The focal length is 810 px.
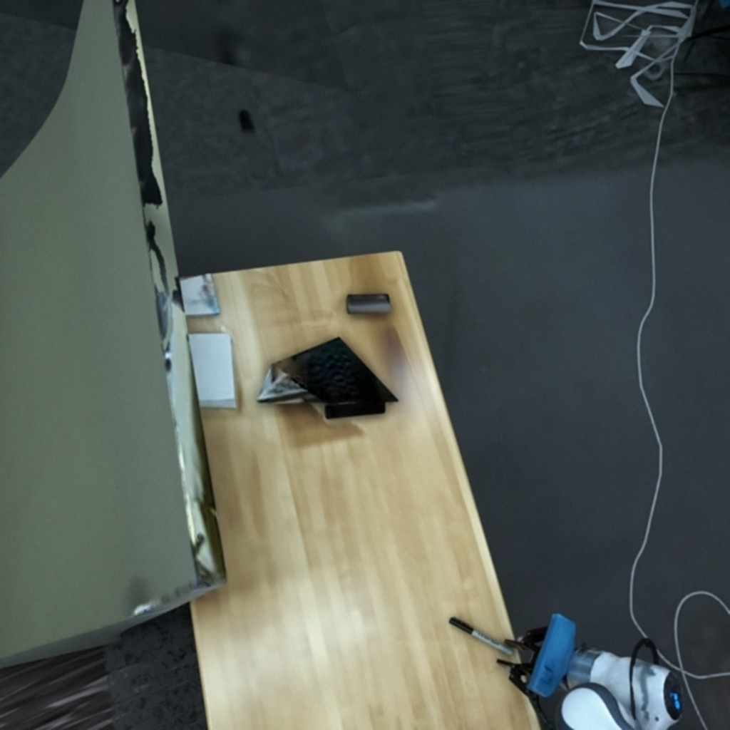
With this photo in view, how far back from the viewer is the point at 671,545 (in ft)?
8.872

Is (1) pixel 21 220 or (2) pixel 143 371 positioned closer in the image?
(2) pixel 143 371

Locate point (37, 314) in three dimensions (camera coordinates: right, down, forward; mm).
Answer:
(-827, -129, 2046)

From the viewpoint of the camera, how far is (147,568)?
4.724ft

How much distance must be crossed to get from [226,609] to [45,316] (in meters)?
0.930

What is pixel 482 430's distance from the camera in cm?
276.5

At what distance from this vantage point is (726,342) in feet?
10.077

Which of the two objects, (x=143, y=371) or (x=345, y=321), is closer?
(x=143, y=371)

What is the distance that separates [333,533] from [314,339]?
42.5cm

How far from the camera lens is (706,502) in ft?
9.143

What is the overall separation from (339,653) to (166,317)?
0.703 metres

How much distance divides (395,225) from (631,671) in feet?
6.714

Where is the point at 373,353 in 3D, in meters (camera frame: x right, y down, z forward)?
(0.020, -0.026, 1.777)

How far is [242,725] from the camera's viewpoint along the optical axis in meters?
1.438

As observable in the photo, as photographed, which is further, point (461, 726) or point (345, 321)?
point (345, 321)

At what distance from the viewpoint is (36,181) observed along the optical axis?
2.135m

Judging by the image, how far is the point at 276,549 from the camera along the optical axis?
157.2cm

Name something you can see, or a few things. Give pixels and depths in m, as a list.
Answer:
- dark grey cylinder (364, 307): 1.777 m
